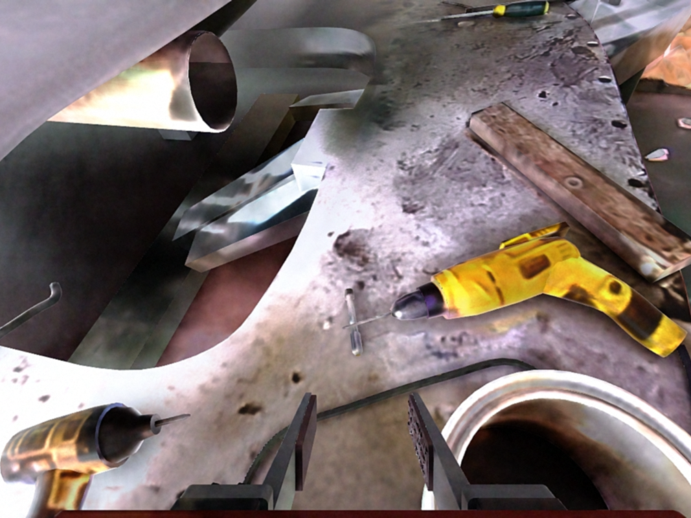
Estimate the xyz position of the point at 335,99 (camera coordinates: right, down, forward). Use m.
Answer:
(-0.032, -0.536, 1.209)

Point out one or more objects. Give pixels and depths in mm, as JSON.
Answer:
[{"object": "yellow drill", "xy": [600, 289], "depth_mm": 374}, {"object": "black power cord", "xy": [486, 364], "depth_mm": 380}, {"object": "wooden plank", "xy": [620, 215], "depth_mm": 441}]

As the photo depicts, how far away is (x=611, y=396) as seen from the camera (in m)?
0.221

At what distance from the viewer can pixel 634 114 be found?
4.566ft

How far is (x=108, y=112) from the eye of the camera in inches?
7.72

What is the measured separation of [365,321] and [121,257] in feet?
4.063

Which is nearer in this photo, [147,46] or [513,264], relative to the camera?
[147,46]

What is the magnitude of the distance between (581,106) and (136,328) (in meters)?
1.179

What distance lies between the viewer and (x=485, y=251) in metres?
0.476

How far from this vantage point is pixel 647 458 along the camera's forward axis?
9.28 inches

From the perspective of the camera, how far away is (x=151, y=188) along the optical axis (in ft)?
5.067

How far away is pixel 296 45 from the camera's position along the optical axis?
41.49 inches

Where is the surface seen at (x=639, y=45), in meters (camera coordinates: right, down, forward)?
(0.885, -0.642, 1.058)

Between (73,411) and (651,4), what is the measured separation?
5.713 ft

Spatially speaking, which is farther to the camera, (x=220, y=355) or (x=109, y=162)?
(x=109, y=162)

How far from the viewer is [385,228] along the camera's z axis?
52.6 centimetres

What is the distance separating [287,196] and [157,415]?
1.512ft

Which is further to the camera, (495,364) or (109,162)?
(109,162)
